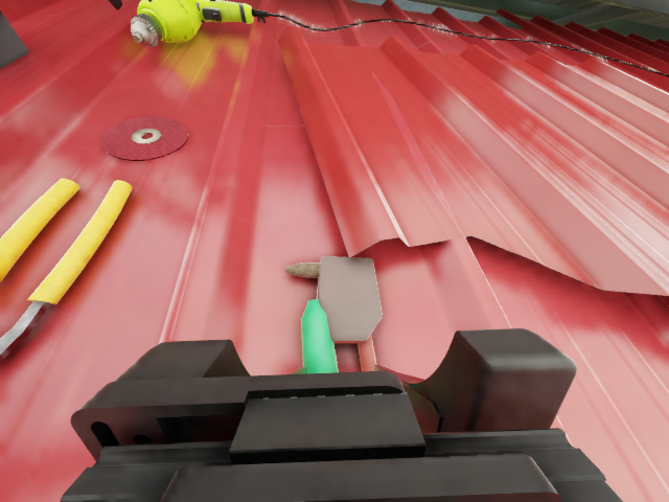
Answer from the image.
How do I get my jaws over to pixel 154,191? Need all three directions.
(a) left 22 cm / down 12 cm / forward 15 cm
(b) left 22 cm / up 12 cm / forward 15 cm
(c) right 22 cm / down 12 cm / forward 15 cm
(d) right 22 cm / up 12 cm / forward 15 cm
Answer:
(b) left 22 cm / up 12 cm / forward 15 cm
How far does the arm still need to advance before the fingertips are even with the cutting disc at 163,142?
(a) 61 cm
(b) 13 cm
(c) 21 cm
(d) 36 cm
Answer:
(c) 21 cm
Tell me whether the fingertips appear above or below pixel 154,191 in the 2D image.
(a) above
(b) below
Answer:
(b) below
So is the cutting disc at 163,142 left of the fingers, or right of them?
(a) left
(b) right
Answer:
(a) left
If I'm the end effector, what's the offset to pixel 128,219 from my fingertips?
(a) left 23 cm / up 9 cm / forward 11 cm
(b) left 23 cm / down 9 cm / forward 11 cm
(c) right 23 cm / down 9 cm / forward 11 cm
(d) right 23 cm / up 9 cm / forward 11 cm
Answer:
(a) left 23 cm / up 9 cm / forward 11 cm
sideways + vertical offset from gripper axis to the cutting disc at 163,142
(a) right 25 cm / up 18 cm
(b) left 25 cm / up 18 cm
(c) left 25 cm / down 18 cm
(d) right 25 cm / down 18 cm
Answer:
(b) left 25 cm / up 18 cm
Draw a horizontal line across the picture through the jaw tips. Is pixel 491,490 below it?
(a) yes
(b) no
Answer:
(a) yes
